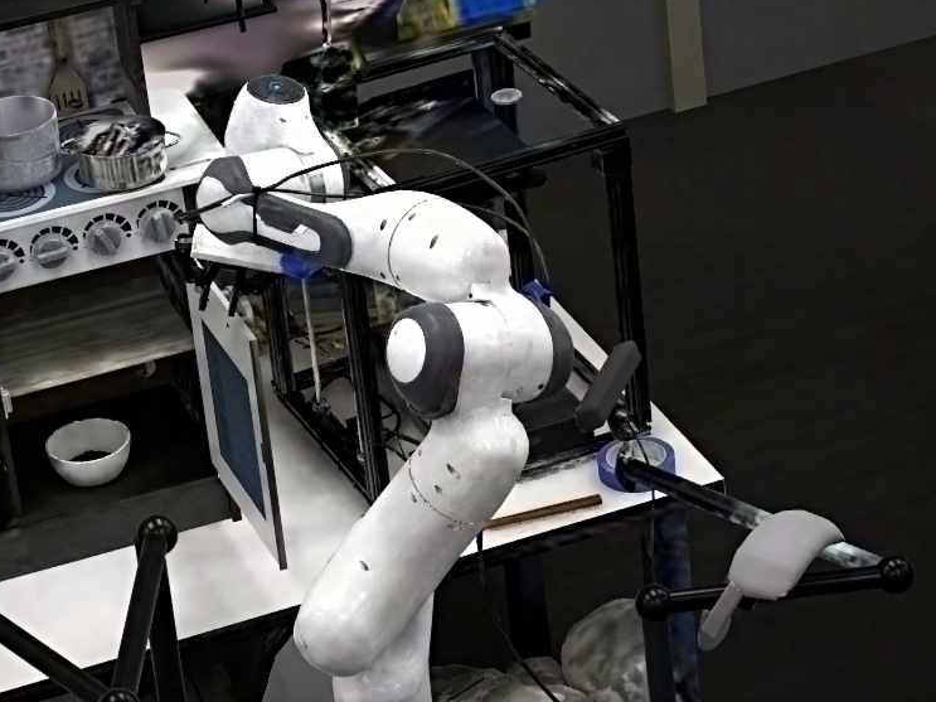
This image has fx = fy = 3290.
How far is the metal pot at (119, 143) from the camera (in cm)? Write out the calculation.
Actual span ≈ 11.9 cm
Edge pixels: (73, 143), (164, 128)
Apparent span = √((164 - 73)² + (143 - 128)²) = 92 px
Depth = focal length × actual span / apparent span = 3290 × 11.9 / 92 = 425.6 cm
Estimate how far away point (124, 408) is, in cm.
458.8
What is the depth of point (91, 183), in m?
4.194
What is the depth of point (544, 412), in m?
4.449
